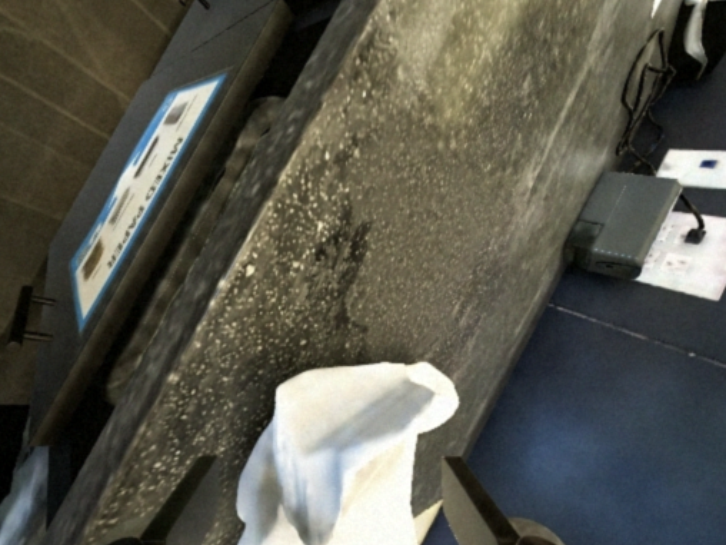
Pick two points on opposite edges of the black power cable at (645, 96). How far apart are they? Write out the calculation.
True span: about 23.0 cm
Edge pixels: (632, 170), (658, 27)
Span in the image = sqrt((658 - 632)^2 + (170 - 27)^2) = 145 px
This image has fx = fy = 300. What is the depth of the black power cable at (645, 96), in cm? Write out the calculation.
Distance from the camera = focal length * true span / span in the image = 300 * 23.0 / 145 = 47.6 cm
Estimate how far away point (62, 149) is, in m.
0.697
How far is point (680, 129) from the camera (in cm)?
54.9
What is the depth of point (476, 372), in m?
0.420
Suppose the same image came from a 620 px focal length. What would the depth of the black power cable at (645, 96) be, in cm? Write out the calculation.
Distance from the camera = focal length * true span / span in the image = 620 * 23.0 / 145 = 98.3 cm
